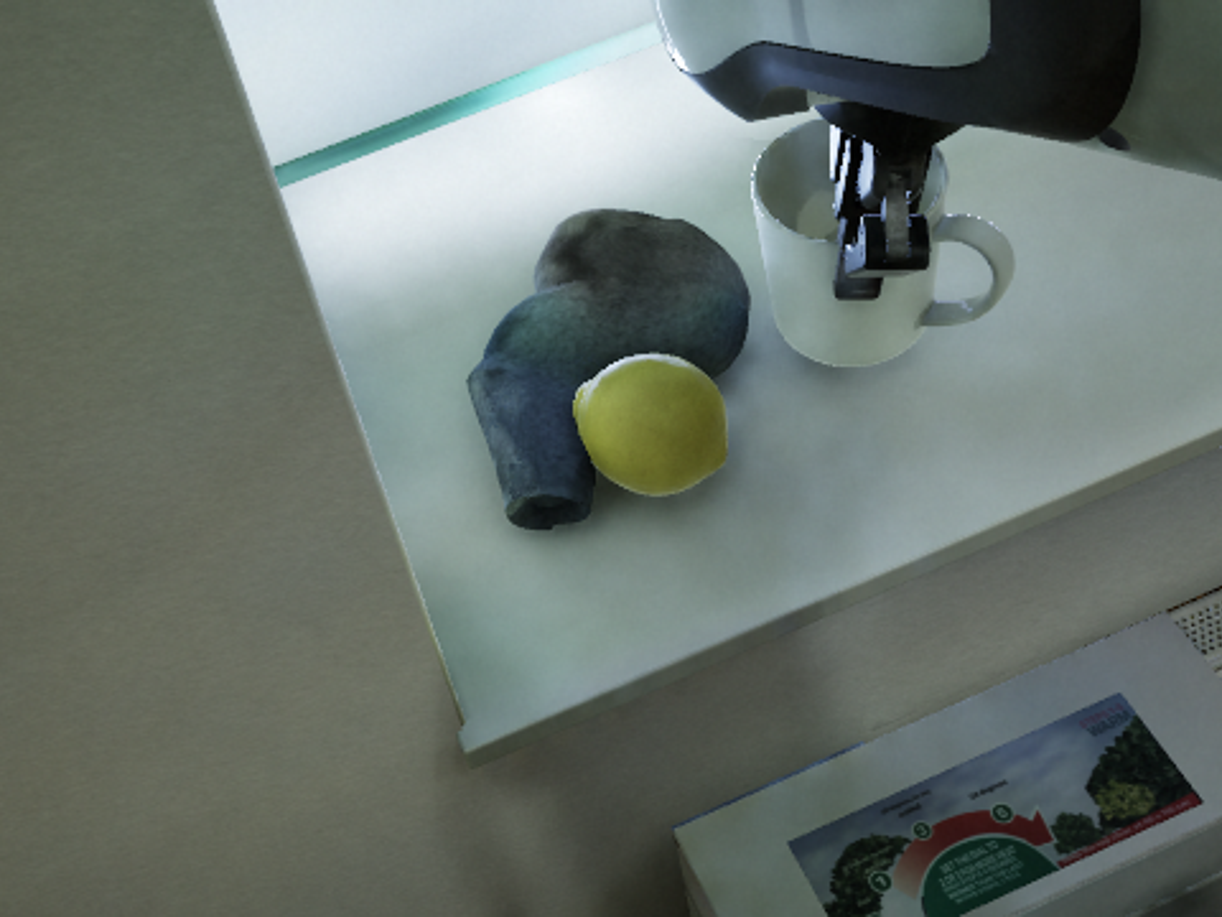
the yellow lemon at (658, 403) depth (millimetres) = 851
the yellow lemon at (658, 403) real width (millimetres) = 70
